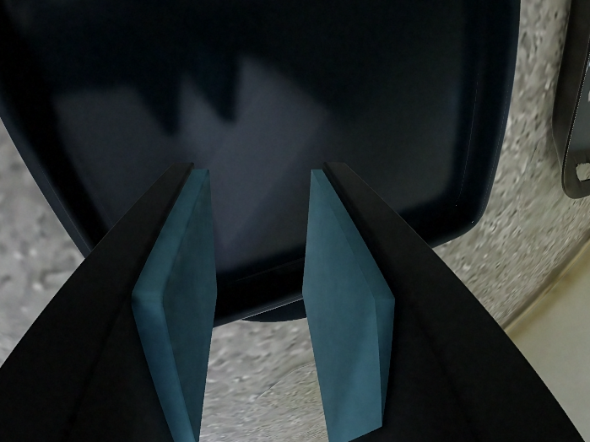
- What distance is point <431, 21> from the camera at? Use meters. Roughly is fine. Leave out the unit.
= 0.10
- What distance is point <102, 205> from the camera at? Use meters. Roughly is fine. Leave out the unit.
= 0.10
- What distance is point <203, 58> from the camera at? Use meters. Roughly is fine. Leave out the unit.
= 0.09
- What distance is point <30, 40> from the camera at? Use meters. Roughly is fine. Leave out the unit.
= 0.06
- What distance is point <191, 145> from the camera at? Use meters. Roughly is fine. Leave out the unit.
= 0.10
